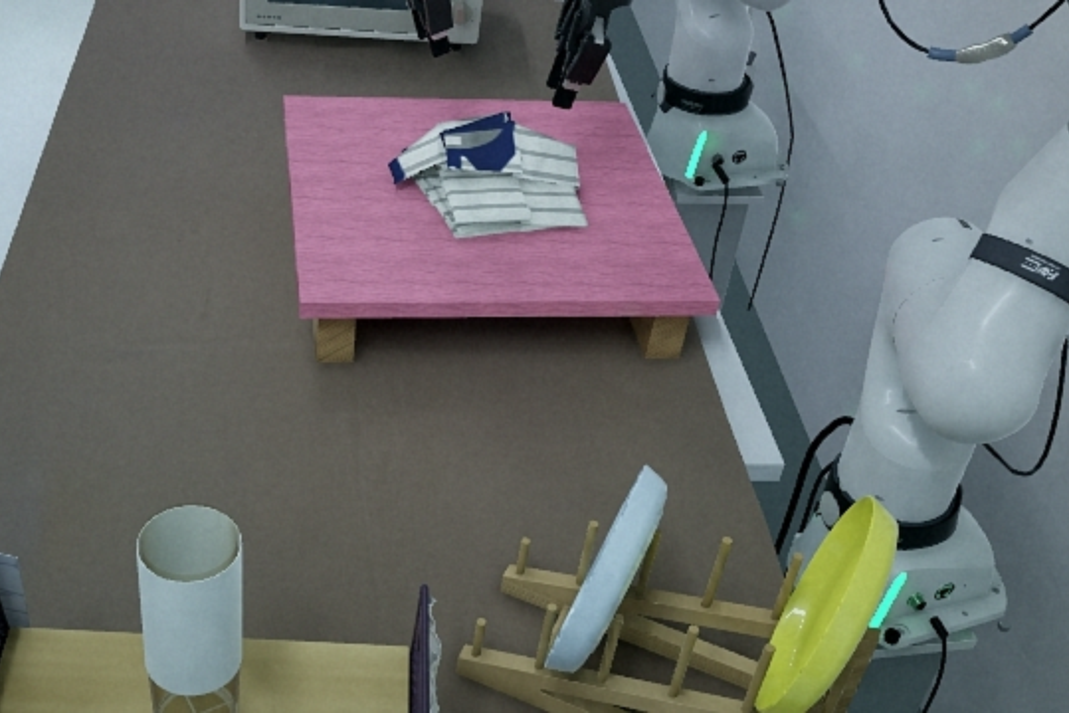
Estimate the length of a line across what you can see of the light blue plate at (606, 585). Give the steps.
True span ≈ 16.8 cm
Opposite edges: (563, 671), (660, 477)
Span in the image = √((660 - 563)² + (671 - 477)²) = 217 px
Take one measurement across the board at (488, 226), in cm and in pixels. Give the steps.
True span ≈ 44.8 cm
Opposite edges: (293, 229), (682, 224)
Span in the image = √((682 - 293)² + (229 - 224)²) = 389 px
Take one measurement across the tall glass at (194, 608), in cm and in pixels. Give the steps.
True span ≈ 6.1 cm
Opposite edges: (141, 608), (241, 608)
Span in the image = 241 - 141 = 100 px
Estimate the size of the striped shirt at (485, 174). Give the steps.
True span ≈ 21.6 cm
Opposite edges: (394, 182), (577, 166)
Span in the image = √((577 - 394)² + (182 - 166)²) = 184 px
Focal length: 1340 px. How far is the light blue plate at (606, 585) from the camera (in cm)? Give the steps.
Distance from the camera = focal length × true span / span in the image = 1340 × 16.8 / 217 = 103.7 cm
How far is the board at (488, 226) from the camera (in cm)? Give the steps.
Distance from the camera = focal length × true span / span in the image = 1340 × 44.8 / 389 = 154.3 cm
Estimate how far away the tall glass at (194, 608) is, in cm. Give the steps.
Distance from the camera = focal length × true span / span in the image = 1340 × 6.1 / 100 = 81.7 cm
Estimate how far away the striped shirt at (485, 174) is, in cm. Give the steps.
Distance from the camera = focal length × true span / span in the image = 1340 × 21.6 / 184 = 157.3 cm
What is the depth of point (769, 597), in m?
1.240
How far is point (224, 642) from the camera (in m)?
0.835
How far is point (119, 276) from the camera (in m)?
1.532
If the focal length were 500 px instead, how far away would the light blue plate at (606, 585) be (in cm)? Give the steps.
Distance from the camera = focal length × true span / span in the image = 500 × 16.8 / 217 = 38.7 cm
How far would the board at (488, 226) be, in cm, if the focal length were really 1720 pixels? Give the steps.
Distance from the camera = focal length × true span / span in the image = 1720 × 44.8 / 389 = 198.1 cm
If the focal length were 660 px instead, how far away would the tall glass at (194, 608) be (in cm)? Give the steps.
Distance from the camera = focal length × true span / span in the image = 660 × 6.1 / 100 = 40.3 cm
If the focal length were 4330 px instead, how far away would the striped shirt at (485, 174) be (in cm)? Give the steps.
Distance from the camera = focal length × true span / span in the image = 4330 × 21.6 / 184 = 508.3 cm
